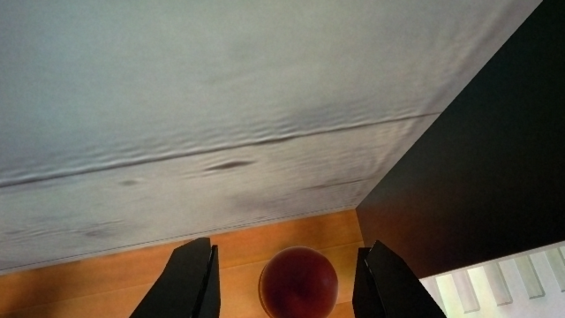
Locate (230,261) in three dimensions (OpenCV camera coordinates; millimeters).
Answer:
(-29, 57, 199)

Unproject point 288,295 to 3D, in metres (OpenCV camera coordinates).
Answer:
(0.002, 0.049, 0.127)

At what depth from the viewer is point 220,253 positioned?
200 millimetres

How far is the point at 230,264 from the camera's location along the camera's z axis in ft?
0.649

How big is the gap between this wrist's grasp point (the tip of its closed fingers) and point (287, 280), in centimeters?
2.1

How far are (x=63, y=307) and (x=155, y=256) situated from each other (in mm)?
53

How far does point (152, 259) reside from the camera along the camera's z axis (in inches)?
7.81

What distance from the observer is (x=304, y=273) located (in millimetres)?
130

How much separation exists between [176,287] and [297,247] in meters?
0.065

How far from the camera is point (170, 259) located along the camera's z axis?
9.5cm

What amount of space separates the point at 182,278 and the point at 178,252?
1.1 centimetres

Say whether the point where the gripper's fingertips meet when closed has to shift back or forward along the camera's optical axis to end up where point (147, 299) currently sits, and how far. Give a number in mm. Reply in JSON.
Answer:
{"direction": "back", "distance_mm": 29}

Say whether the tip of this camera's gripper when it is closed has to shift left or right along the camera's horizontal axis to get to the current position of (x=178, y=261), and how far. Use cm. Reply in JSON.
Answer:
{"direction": "left", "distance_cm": 2.9}

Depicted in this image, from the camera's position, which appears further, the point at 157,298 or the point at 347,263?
the point at 347,263

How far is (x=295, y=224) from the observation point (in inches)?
8.11

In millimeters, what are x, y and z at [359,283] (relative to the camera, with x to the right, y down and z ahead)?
(22, 35, 101)

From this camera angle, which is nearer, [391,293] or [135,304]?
[391,293]

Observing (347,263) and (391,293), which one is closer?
(391,293)

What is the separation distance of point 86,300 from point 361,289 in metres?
0.161

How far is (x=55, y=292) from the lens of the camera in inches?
7.55

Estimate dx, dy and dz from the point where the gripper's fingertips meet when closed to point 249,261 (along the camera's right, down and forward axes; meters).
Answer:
(-0.020, 0.024, 0.088)

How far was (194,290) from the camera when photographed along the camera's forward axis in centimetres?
8.5

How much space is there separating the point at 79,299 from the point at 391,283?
0.175m

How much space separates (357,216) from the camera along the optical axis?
20.8 centimetres

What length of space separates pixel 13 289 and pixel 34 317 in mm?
20
